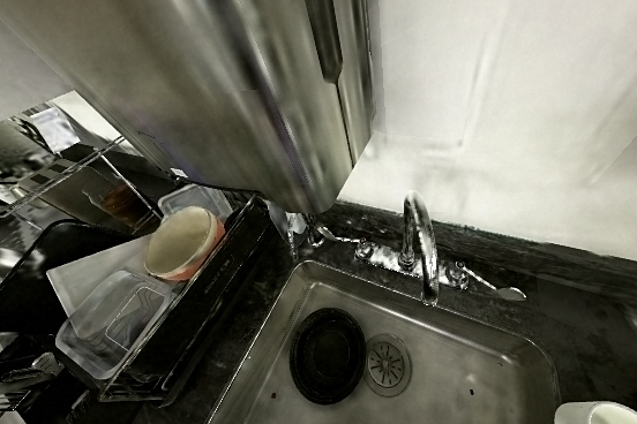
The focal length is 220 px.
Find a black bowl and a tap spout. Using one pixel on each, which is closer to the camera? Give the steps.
Black bowl: pixel (329, 371), depth ≈ 52.4 cm
Tap spout: pixel (431, 284), depth ≈ 24.2 cm
Comparison: 24.2 < 52.4
Answer: tap spout
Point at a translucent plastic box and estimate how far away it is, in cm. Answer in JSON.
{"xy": [110, 319], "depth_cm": 44.7}
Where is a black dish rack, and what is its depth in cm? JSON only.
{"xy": [212, 288], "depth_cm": 45.7}
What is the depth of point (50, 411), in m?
0.345
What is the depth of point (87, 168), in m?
0.793
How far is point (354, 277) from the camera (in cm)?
53.3
